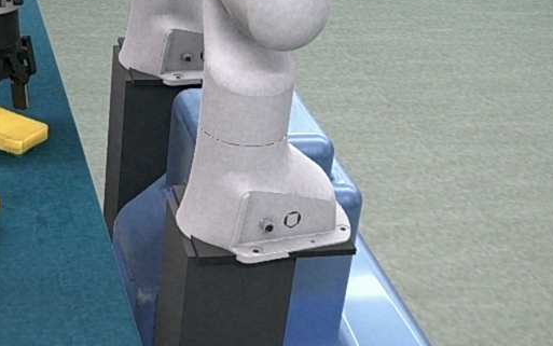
point (21, 67) z distance from camera: 1.52 meters.
point (134, 93) depth from viewpoint: 1.78 meters.
farther item, point (336, 198) vs point (224, 146): Point (336, 198).
the yellow sponge at (13, 127) camera distance: 1.53 meters.
distant one of point (197, 149), point (127, 276): Point (127, 276).
